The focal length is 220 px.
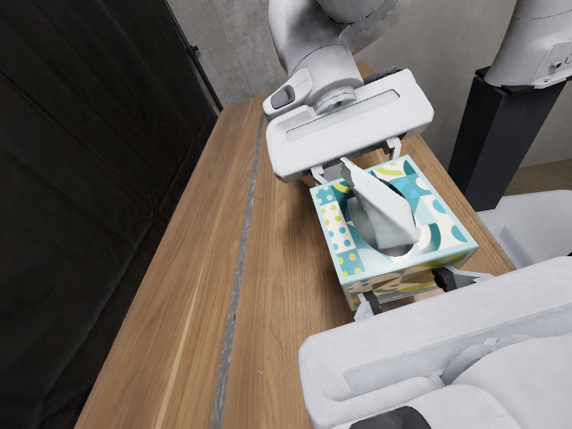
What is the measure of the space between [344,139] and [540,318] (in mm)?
219

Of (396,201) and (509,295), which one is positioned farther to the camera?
(396,201)

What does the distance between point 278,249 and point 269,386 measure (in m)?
0.236

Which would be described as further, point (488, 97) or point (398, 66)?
point (398, 66)

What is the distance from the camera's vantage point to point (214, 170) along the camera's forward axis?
0.792 m

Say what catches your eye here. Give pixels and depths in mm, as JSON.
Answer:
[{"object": "tissue", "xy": [386, 228], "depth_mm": 175}]

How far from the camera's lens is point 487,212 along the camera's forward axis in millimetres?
914

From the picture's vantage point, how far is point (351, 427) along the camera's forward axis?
89 mm

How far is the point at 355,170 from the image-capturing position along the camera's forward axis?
164 millimetres

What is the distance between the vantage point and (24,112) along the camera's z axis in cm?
39.7

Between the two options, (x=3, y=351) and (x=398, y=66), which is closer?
(x=3, y=351)

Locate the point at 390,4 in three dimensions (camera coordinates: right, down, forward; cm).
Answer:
(11.3, -22.6, 24.1)

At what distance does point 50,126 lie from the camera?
43.1 cm

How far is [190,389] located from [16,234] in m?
0.389

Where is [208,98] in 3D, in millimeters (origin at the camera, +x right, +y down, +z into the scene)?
(-404, -606, 1170)

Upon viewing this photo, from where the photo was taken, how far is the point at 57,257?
0.412 metres

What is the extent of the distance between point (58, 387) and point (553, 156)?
2.313 metres

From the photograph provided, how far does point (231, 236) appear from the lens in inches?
21.95
